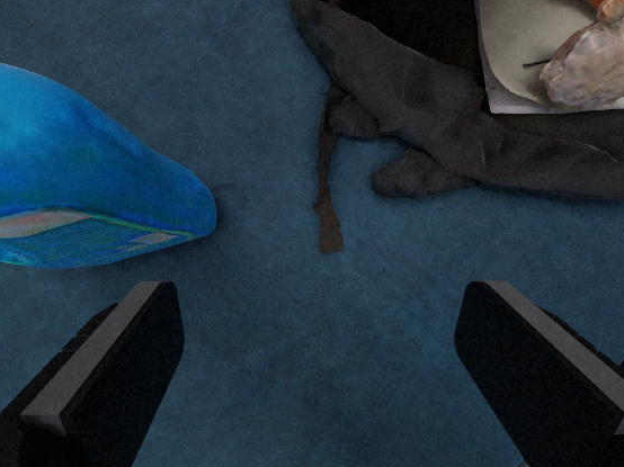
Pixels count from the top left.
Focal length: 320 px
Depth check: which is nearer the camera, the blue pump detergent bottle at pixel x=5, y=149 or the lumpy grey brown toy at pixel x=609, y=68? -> The blue pump detergent bottle.
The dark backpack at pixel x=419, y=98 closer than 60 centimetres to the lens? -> Yes.
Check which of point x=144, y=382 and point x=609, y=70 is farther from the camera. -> Point x=609, y=70.
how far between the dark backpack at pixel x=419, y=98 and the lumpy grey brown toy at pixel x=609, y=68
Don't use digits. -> Thirteen centimetres.
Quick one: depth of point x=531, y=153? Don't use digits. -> Twenty-eight centimetres.
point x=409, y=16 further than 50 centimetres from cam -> No.
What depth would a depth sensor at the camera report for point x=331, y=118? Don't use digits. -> Twenty-nine centimetres.
